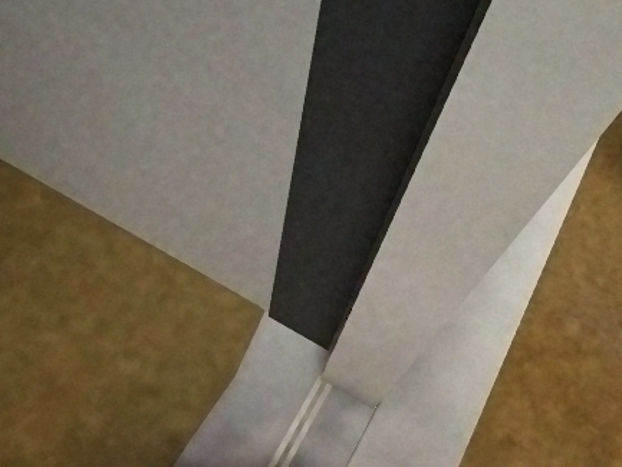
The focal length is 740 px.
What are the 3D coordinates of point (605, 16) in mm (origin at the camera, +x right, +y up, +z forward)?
(24, 18, 65)

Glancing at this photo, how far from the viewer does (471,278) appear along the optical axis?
111 millimetres

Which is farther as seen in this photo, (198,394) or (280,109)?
(198,394)

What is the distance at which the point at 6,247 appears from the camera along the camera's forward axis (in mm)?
196

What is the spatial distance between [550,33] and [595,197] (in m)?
0.463

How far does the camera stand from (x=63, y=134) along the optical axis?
170 mm

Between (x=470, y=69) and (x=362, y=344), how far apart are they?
0.087 metres

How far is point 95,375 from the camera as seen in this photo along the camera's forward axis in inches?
7.22

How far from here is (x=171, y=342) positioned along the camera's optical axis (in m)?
0.189

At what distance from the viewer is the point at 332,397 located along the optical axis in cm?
18.9

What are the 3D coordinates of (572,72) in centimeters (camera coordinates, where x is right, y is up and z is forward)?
(2.4, 1.5, 7.2)

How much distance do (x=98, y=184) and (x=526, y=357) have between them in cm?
33.3

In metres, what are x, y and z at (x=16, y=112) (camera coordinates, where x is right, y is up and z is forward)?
(-0.072, 0.029, 0.173)

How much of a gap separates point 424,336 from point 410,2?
0.068 meters

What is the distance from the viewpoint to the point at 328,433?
185 millimetres

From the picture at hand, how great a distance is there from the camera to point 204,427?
0.597 feet

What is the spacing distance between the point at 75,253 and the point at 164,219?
0.111 feet

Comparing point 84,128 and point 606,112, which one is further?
point 84,128

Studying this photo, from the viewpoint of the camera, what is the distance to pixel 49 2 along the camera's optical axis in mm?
125

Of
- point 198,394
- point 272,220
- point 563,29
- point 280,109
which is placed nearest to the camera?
point 563,29

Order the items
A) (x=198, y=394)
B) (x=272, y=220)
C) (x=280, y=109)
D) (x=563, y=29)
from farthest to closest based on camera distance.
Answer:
(x=198, y=394) > (x=272, y=220) > (x=280, y=109) > (x=563, y=29)

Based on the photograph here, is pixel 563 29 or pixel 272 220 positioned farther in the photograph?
pixel 272 220

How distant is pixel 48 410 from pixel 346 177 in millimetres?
105
